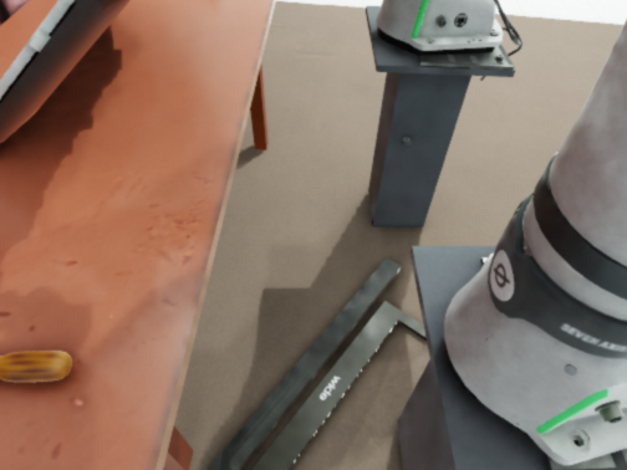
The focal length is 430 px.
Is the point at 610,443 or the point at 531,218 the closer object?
the point at 531,218

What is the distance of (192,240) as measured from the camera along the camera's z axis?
0.465 meters

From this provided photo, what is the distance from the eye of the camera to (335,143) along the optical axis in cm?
131.2

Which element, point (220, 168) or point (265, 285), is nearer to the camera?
point (220, 168)

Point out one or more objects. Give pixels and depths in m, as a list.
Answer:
- yellow handled screwdriver [45,369]: 0.354 m
- long black bar [238,458]: 0.749 m

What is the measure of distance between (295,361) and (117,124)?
54.1cm

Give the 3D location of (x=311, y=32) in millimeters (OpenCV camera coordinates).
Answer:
(-4, -838, 1762)

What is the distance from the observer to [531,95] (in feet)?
4.955

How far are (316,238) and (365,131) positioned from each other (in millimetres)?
465

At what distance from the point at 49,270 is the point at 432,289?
37.6cm

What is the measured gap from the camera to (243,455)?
0.751m

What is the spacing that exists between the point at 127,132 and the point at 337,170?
0.729 m

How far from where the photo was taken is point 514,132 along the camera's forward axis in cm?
136.6

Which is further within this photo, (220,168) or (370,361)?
(370,361)

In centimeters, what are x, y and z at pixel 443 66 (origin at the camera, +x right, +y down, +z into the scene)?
(22.1, -28.6, 70.6)

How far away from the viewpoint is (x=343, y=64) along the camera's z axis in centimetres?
161.2

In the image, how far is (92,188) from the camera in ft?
1.679

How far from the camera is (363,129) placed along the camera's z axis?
1358 millimetres
